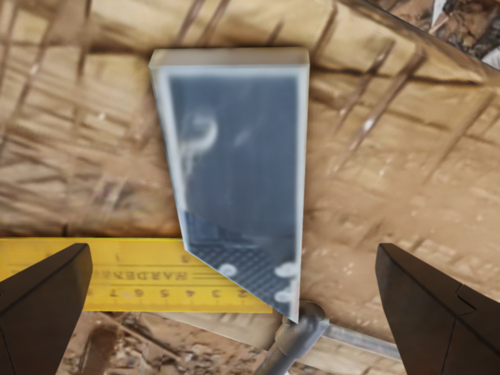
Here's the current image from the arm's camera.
**Question:** Checking alignment with the surface at x=146, y=272: does the arm go left or right?
**Answer:** Left.

**Question:** Compute the distance along the gripper's forward axis from the finger tips to the surface at x=146, y=272. Roughly is fine.
**Answer:** Roughly 4 cm.

**Question:** how far should the hand go to the side and up or down to be in front of the surface at x=211, y=265
Roughly is fine.
**Answer:** Left 1 cm, down 3 cm.

**Question:** How far forward must the end effector still travel before its fingertips come level with the surface at x=211, y=265? Roughly is fine.
**Answer:** Roughly 3 cm.

**Question:** In the image seen by the wrist camera, must the arm shift upward or downward to aim at the surface at x=146, y=272?
**Answer:** Down.

